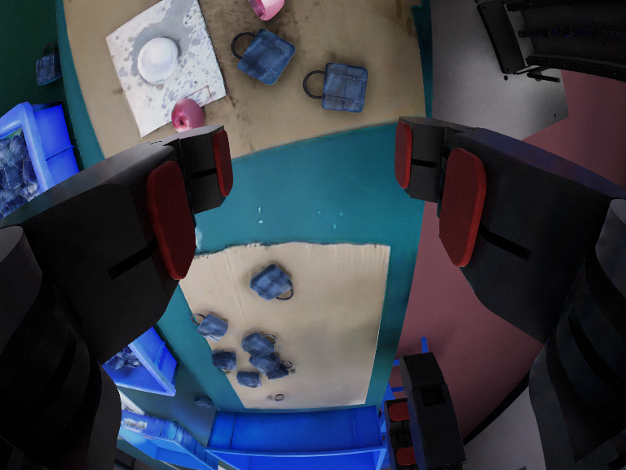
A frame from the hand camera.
Which has the larger depth value, the spot at (234, 275) or the white square card at (203, 82)?
The spot at (234, 275)
I want to know how far the white round cap at (151, 63) is from the camera.
About 194 millimeters
Estimate the distance between the camera and the spot at (366, 312).
About 374 millimeters
